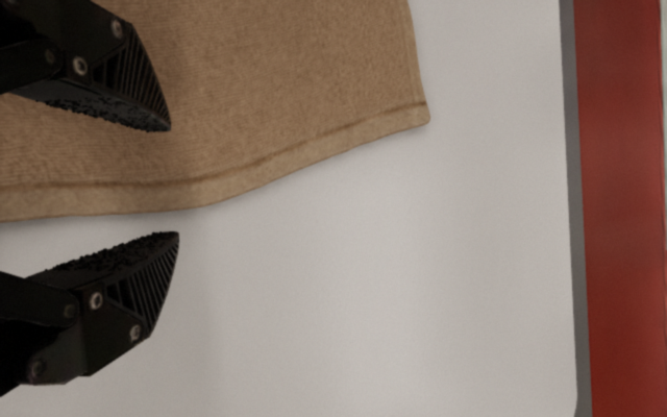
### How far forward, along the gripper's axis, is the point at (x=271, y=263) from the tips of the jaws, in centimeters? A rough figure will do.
7

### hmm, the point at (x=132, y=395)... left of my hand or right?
left

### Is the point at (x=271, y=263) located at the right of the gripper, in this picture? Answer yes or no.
Yes

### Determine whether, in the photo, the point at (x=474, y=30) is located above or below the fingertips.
Above

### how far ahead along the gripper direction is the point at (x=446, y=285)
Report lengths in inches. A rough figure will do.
6

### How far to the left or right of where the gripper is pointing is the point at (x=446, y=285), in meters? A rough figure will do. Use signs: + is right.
0.15

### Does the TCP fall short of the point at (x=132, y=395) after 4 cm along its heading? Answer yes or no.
No

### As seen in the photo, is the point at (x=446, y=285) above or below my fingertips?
Below

